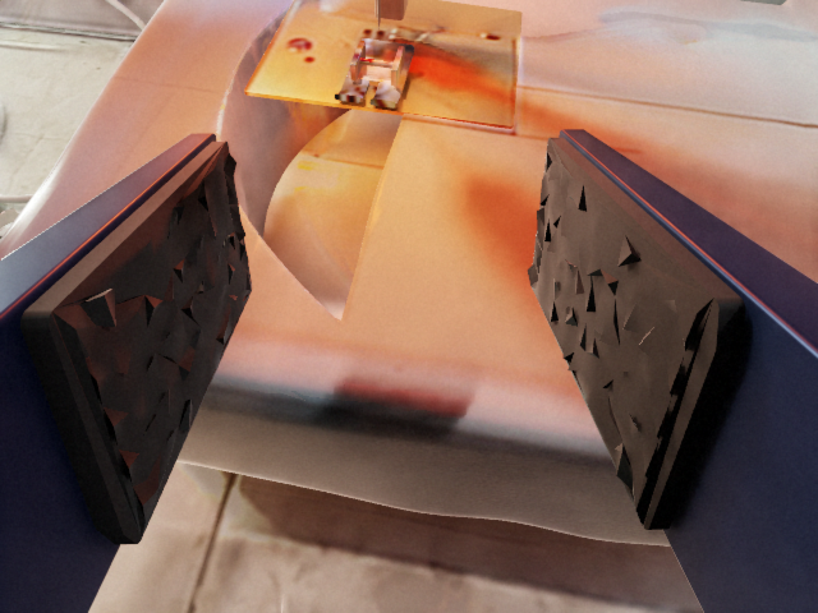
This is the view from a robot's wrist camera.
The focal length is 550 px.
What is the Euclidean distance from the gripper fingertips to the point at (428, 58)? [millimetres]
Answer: ~93 millimetres
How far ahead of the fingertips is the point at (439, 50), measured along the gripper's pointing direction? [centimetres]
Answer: ~9.5 centimetres
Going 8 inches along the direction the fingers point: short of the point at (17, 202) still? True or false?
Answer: false
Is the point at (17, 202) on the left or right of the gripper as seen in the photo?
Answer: left
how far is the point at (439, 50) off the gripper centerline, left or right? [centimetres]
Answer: right: 1.5 centimetres
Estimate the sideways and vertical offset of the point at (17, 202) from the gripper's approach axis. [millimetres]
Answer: left: 155 millimetres, down: 46 millimetres
